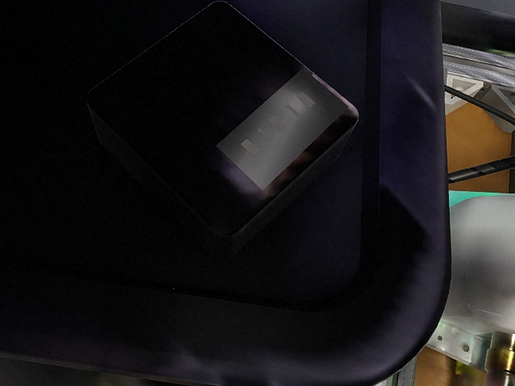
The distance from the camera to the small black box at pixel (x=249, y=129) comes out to 29.5cm.
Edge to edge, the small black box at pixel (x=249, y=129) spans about 12.2cm.
